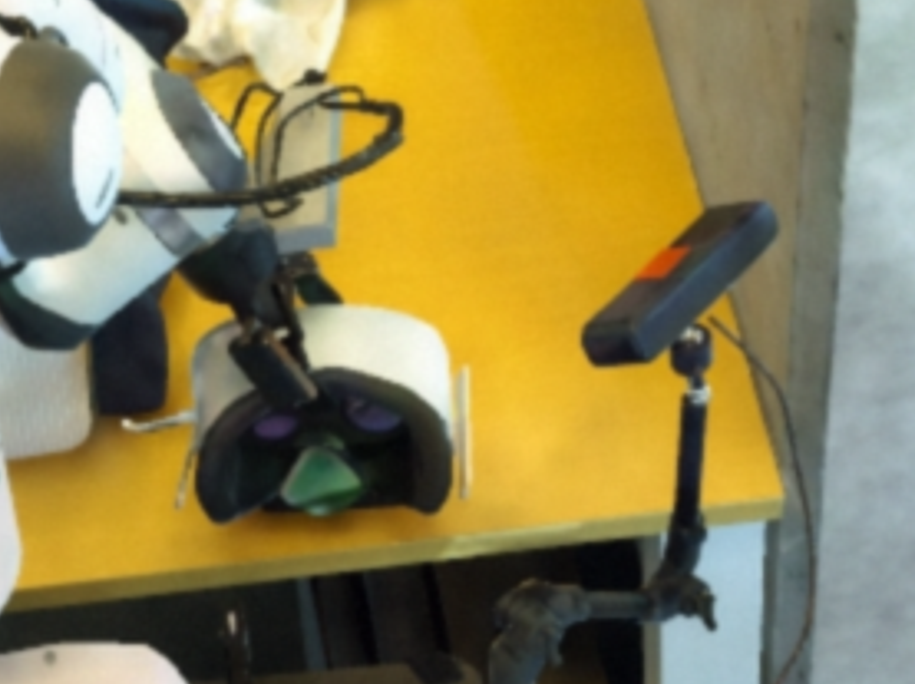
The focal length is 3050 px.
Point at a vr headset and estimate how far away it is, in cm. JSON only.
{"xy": [407, 454], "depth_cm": 209.5}
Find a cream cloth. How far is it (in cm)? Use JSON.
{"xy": [272, 1], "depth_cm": 255.1}
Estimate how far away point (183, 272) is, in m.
1.995
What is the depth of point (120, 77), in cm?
164.1
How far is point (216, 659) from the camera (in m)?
3.058
